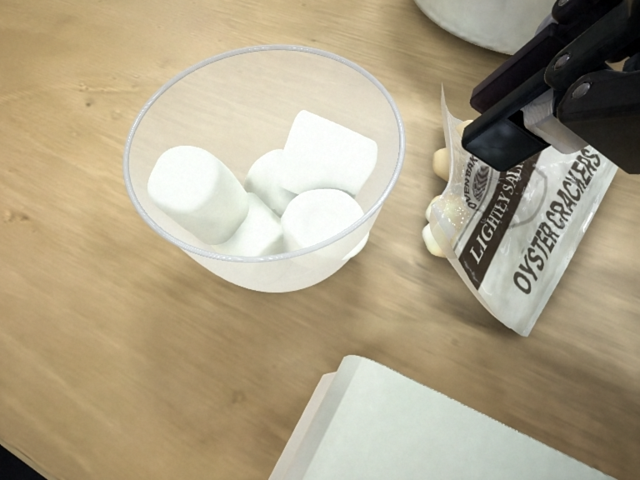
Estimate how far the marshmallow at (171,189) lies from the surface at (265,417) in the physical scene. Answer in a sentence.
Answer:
The Euclidean distance from the surface at (265,417) to the marshmallow at (171,189) measures 3.5 inches.
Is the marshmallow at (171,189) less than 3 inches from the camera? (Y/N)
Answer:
N
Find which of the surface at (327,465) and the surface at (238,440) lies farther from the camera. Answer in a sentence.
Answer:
Looking at the surface at (327,465) and the surface at (238,440), the one further back is the surface at (238,440).
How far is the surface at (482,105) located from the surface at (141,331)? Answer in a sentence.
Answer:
The direct distance between the surface at (482,105) and the surface at (141,331) works out to 6.3 inches.
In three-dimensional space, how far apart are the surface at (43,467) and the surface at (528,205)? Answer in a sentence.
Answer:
The distance from the surface at (43,467) to the surface at (528,205) is 8.1 inches.
